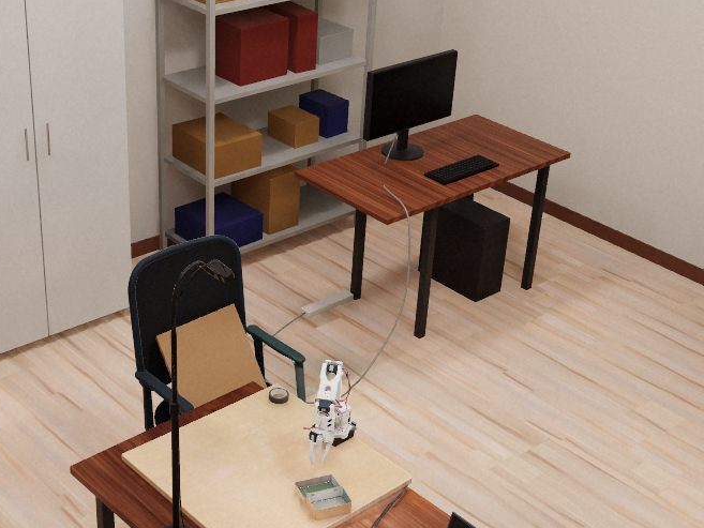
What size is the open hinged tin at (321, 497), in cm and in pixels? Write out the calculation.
Actual size ≈ 12.3 cm
Edge pixels: (303, 502), (346, 492)
Size in pixels = sqrt((346 - 303)^2 + (502 - 492)^2) = 44 px
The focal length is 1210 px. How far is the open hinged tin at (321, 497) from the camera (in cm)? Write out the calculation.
Distance from the camera = focal length * actual size / size in pixels = 1210 * 12.3 / 44 = 338.2 cm
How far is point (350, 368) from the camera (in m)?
5.354
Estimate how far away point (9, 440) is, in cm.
481.2
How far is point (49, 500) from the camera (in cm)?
450.3
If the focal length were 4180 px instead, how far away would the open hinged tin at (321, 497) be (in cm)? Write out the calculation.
Distance from the camera = focal length * actual size / size in pixels = 4180 * 12.3 / 44 = 1168.5 cm
